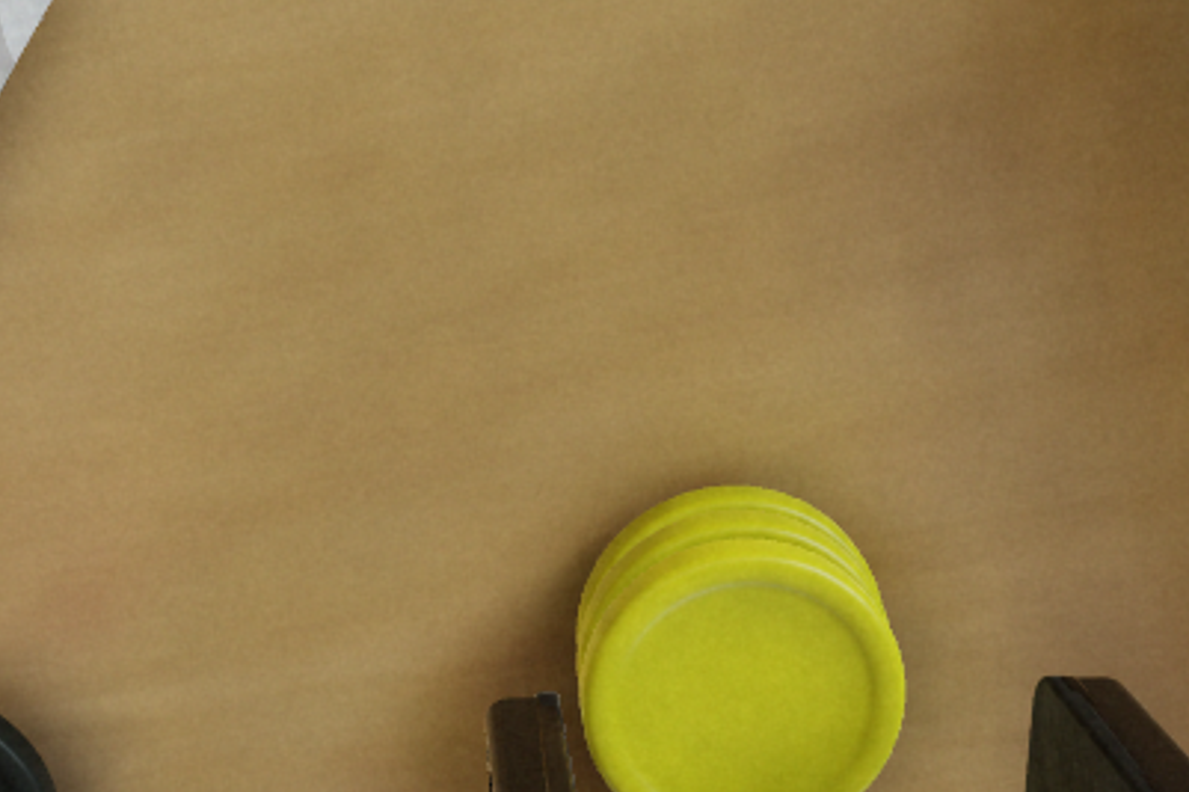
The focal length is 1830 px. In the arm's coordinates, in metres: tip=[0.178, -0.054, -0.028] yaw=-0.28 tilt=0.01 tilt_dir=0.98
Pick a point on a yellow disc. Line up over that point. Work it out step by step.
Yellow disc: pixel (612, 582)
Spot straight below the gripper: (765, 717)
Offset right in the image ≈ -0.015 m
Offset up in the image ≈ 0.012 m
Image right, in the arm's axes = (cos(yaw), sin(yaw)) = (cos(-0.28), sin(-0.28)) = (0.961, -0.276)
Image up, in the arm's axes = (-sin(yaw), cos(yaw)) = (0.276, 0.961)
Move = offset right × image right + offset up × image up = -0.015 × (0.961, -0.276) + 0.012 × (0.276, 0.961) = (-0.011, 0.016) m
New position = tip + move = (0.178, -0.054) + (-0.011, 0.016) = (0.167, -0.038) m
Distance to move = √((-0.011)² + 0.016²) = 0.019 m
Lined up before moving (within 0.02 m)? 0.019 < 0.02, so yes
